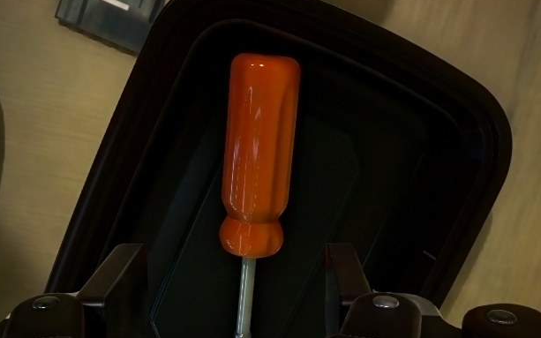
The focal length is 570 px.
I'd like the distance from the camera to the surface at <447, 216>. Give it in mm. Answer: 237 millimetres
Judging from the image, how far is the surface at <447, 216> from the surface at <100, 158>? Give it in mm. Answer: 142 millimetres
What's the depth to the surface at <534, 334>? Give it in mm. Answer: 86 millimetres
If I drew a straight line from the surface at <534, 334> to the surface at <177, 204>, how long would it be? Give it in mm. Answer: 201 millimetres
Where along the depth axis is the surface at <263, 250>, counting from the camera? Give it in mm. Answer: 244 millimetres
